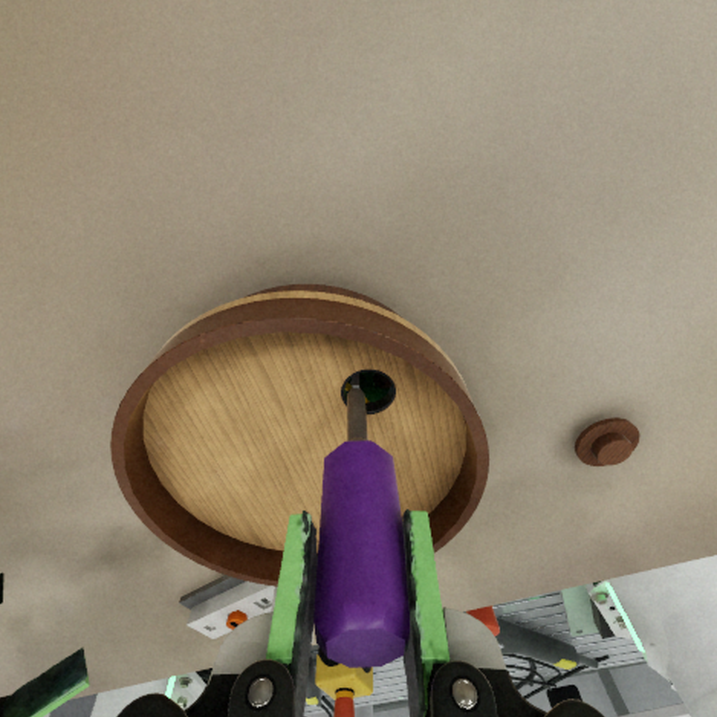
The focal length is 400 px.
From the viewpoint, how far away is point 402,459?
209 millimetres

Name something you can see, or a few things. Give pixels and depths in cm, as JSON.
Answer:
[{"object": "screwdriver", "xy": [355, 493], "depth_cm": 11.6}, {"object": "plug", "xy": [603, 448], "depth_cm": 25.0}]

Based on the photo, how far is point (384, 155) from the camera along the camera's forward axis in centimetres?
18.4

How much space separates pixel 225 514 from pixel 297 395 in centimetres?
9.7

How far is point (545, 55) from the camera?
0.17 metres

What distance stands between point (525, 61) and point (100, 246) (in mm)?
210

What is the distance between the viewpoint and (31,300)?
0.21 m

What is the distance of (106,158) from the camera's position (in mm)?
181

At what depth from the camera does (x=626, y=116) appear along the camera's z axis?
17.9cm

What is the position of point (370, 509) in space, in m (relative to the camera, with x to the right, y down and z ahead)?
(0.003, 0.042, 0.110)

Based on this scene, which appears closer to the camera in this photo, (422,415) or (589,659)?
(422,415)

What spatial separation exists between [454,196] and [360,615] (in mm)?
177

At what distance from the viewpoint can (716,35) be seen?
0.17 metres

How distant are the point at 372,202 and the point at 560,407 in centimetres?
17.5

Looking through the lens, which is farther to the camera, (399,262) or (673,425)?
(673,425)

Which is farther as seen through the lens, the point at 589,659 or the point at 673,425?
the point at 589,659

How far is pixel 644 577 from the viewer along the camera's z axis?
47.5cm

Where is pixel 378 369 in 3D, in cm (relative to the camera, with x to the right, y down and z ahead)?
(0.9, 0.5, 18.1)
